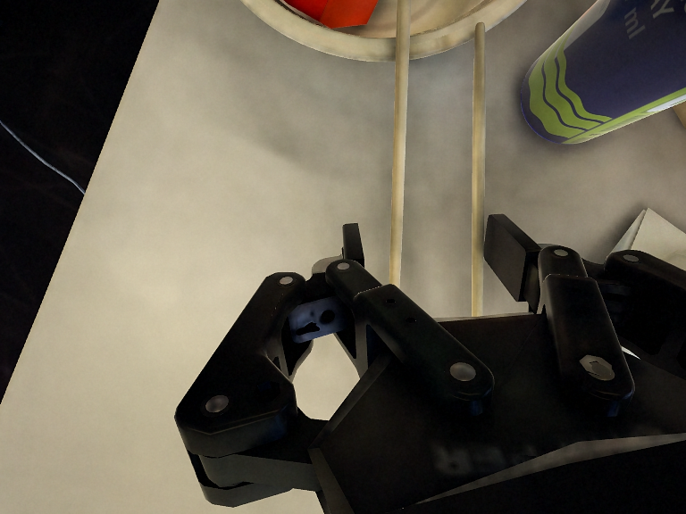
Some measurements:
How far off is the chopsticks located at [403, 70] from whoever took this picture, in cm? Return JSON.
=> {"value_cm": 13.7}
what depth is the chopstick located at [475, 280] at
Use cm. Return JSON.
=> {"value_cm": 16.6}
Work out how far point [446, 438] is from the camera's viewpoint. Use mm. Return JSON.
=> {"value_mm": 66}
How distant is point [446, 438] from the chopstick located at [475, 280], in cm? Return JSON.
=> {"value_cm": 11.0}
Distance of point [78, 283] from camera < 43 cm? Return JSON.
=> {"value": true}
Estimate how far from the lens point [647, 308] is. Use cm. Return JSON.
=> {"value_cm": 11.7}
